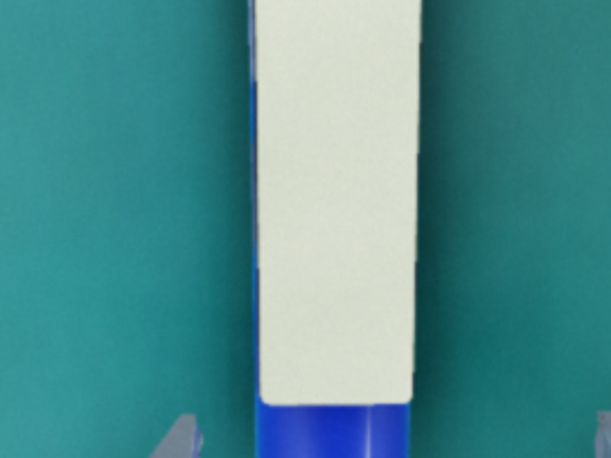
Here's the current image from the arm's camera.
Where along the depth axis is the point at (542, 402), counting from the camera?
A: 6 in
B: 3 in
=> A
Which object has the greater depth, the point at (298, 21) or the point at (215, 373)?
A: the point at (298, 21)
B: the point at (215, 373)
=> B
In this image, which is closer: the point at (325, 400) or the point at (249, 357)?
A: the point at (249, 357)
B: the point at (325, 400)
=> B
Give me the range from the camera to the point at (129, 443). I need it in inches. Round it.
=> 6 in.
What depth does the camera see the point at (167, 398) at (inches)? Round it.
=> 6 in.
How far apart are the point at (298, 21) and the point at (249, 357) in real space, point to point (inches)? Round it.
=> 2 in.
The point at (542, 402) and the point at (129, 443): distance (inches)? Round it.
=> 2 in.
